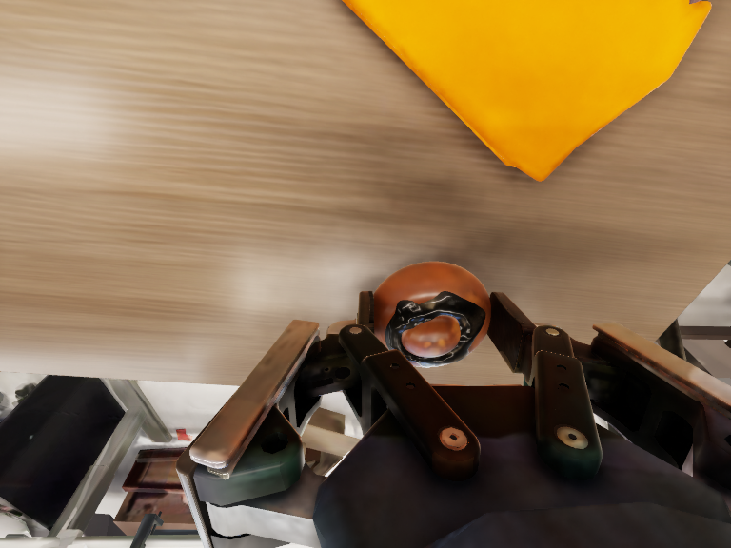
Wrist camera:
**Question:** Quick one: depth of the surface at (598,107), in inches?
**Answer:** 5.0 in

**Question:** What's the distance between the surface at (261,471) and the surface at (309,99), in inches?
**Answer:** 5.3 in

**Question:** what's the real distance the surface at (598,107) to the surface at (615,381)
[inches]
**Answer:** 4.0 in

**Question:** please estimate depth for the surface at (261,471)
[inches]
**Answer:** 2.7 in

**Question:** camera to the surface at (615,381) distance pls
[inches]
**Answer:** 4.5 in

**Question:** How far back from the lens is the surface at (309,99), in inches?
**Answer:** 5.5 in

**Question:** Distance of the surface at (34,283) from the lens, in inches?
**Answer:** 7.8 in

